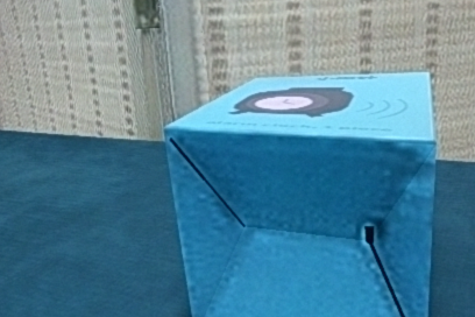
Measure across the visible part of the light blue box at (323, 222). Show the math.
Actual span ≈ 7.3 cm
Edges: (178, 227), (432, 219)
Span in the image = sqrt((432 - 178)^2 + (227 - 219)^2) = 254 px
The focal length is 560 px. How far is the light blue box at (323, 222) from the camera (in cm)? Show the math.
Depth = focal length * actual span / span in the image = 560 * 7.3 / 254 = 16.1 cm
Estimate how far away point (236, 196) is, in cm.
16.3
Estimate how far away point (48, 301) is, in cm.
21.1
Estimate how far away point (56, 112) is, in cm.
64.6
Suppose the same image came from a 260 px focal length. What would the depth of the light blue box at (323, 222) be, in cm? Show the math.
Depth = focal length * actual span / span in the image = 260 * 7.3 / 254 = 7.5 cm
